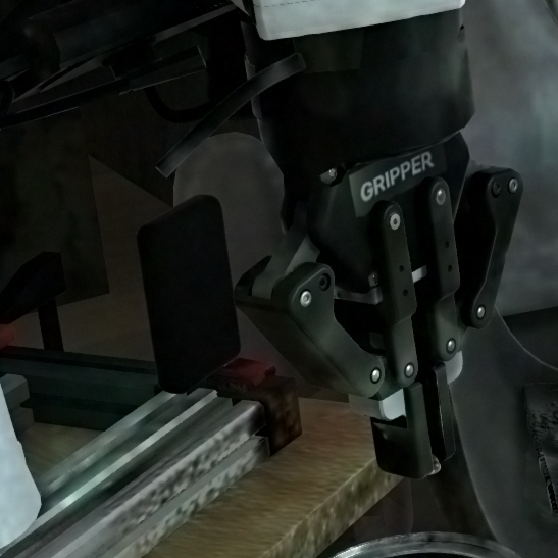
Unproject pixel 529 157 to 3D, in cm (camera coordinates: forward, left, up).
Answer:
(212.2, -24.6, 11.9)

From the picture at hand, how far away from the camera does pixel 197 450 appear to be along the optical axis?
125.1 centimetres

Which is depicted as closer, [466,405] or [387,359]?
[387,359]

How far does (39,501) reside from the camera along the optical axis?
117.6 cm

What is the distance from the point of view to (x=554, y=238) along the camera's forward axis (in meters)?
2.161

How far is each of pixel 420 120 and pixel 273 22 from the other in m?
0.085

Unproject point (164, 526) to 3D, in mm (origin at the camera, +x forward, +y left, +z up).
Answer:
(1224, 65, -140)

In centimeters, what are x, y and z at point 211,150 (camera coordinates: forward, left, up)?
(210.1, 6.5, 12.4)

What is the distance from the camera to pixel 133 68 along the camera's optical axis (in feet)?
2.467

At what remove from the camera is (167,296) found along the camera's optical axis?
1.280 m

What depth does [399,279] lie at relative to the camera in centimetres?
73.8

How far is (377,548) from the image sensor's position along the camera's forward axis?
82.2cm

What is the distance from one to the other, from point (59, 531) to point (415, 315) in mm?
449

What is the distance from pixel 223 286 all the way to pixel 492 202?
0.561 metres

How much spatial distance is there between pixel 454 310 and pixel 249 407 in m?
0.542

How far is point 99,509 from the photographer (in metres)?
1.189

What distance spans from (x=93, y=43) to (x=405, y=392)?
0.163 meters

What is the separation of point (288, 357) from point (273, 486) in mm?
544

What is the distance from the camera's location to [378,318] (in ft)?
2.447
